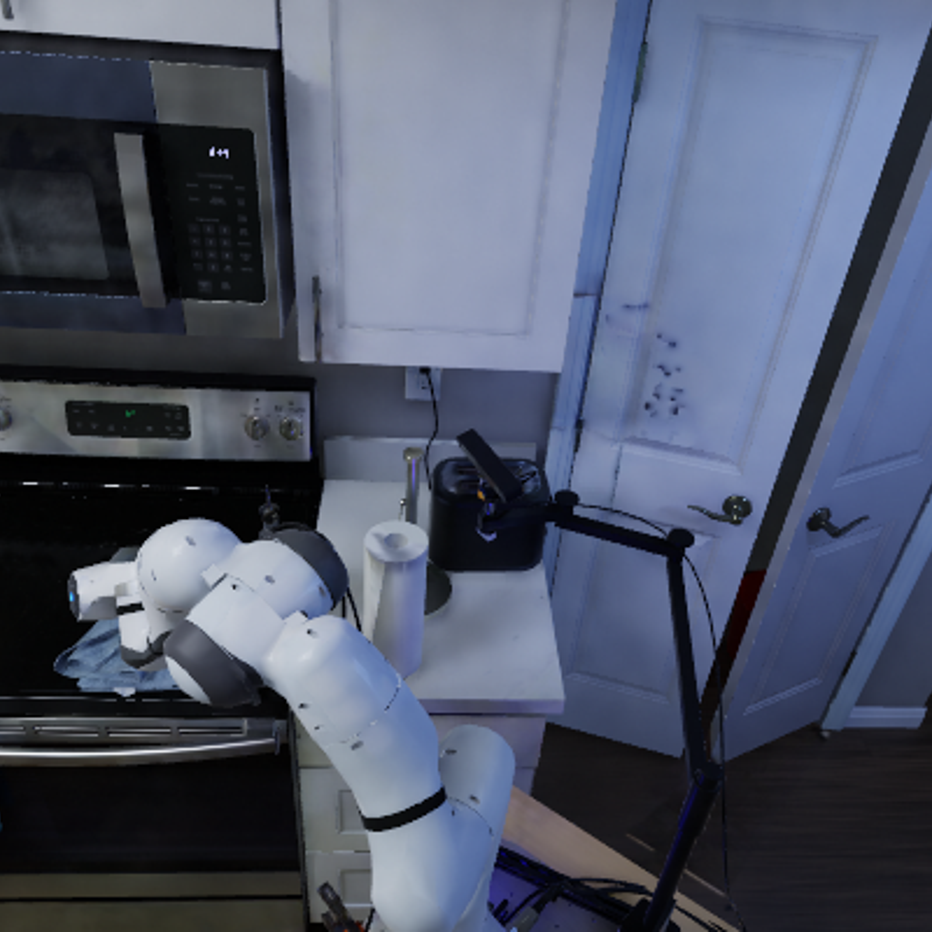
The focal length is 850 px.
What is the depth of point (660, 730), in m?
2.44
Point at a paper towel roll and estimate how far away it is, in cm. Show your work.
Pixel: (392, 609)
Endpoints: (364, 598), (424, 598)
Size in the image = 424 − 364 = 60 px
Actual size ≈ 10.0 cm
Depth = focal length × actual size / size in the image = 850 × 10.0 / 60 = 141.7 cm
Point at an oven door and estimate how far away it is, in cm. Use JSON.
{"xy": [133, 823], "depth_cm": 165.9}
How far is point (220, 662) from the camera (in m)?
0.86
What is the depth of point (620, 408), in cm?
190.7
